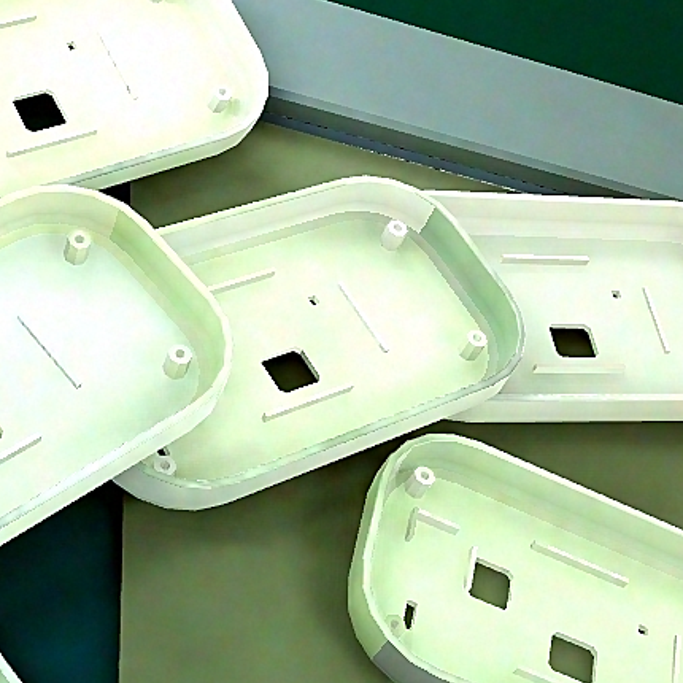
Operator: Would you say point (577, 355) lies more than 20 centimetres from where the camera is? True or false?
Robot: True
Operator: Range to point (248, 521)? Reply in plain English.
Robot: The camera's distance to point (248, 521) comes out to 35.8 centimetres.
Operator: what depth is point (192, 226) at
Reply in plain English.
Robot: Measured from the camera, point (192, 226) is 37.0 centimetres away.
